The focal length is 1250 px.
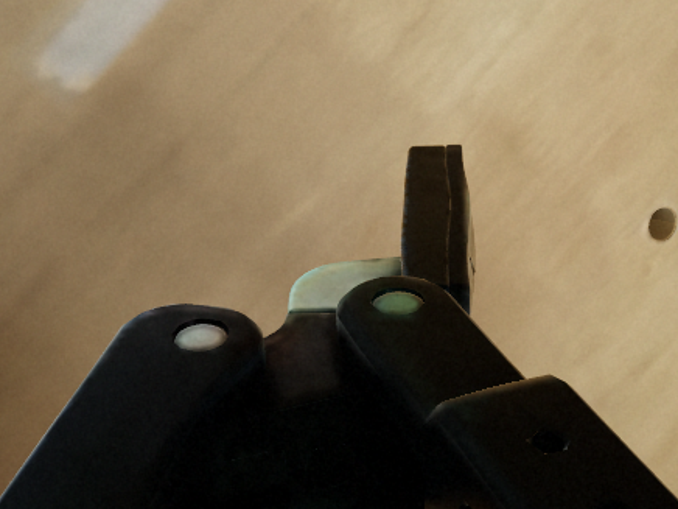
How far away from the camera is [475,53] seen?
30.1 centimetres

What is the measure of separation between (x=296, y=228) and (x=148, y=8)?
0.198 feet

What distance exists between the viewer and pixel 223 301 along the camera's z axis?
11.38 inches

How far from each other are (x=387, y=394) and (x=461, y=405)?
0.041 feet

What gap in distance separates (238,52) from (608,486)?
7.97 inches

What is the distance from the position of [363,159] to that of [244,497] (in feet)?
0.60

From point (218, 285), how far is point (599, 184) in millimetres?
105

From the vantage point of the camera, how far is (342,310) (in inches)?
4.69

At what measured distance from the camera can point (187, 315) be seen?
11.9 cm

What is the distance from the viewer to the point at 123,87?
0.27 meters

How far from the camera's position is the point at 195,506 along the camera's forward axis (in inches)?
4.70

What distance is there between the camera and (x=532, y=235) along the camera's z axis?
320mm

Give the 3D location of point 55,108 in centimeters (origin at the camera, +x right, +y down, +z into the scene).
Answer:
(-5.9, -3.1, 26.4)

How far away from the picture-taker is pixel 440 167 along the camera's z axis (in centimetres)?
15.3

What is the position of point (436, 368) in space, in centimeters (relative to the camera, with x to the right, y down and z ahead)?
(0.9, 1.0, 10.9)

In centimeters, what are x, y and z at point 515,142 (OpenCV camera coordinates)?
(4.4, -2.8, 31.1)

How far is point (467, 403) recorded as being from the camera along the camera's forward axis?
98 millimetres
